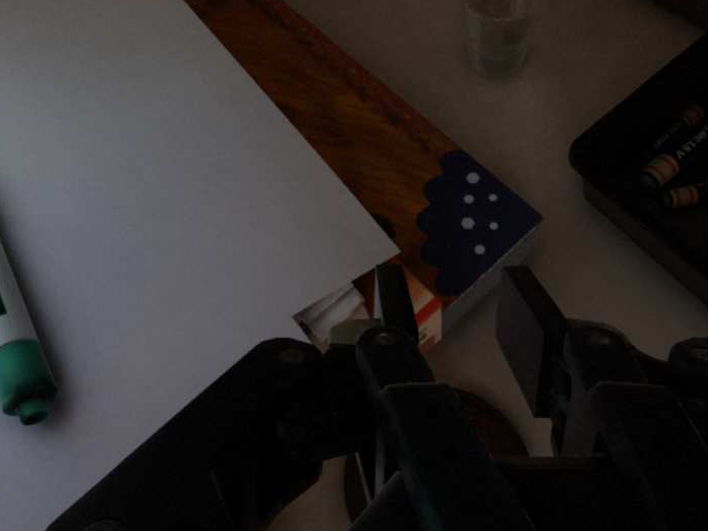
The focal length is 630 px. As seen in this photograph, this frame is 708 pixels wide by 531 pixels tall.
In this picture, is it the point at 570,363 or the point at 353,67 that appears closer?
the point at 570,363

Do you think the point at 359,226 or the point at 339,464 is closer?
the point at 359,226

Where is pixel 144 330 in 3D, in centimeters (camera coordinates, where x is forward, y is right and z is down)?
(24.2, -8.0, 2.4)

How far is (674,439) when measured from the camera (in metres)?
0.091

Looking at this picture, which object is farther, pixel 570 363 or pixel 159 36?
pixel 159 36

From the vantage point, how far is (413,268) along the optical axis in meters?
0.313

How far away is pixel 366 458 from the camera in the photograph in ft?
0.413

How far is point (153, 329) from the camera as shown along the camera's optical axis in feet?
0.792

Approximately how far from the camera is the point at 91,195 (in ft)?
0.877

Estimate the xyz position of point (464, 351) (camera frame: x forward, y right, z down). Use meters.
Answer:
(0.346, 0.060, 0.046)

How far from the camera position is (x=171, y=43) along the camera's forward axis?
0.293 m

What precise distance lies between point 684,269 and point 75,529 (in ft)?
1.044

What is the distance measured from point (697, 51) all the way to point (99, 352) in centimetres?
33.2

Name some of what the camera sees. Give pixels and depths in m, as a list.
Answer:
- battery (676,158): 0.353 m
- small glass (511,0): 0.386 m

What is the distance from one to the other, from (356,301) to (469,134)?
191mm

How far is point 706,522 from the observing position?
0.254 feet

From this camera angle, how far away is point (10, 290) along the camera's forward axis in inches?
9.54

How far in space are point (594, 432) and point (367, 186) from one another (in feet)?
0.789
